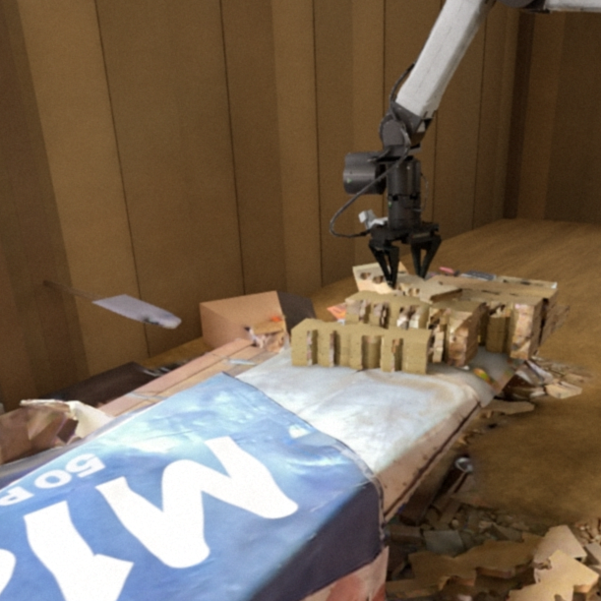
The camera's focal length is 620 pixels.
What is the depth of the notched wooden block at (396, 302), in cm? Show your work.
Actual size ~ 23.4 cm
Opposite edges: (346, 298), (479, 311)
Apparent size = sqrt((479 - 346)**2 + (311 - 298)**2) = 134 px
Depth = focal length * actual size / apparent size = 620 * 23.4 / 134 = 108.3 cm
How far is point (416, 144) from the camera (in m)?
1.020
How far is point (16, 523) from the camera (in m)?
0.681
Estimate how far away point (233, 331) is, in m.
1.694
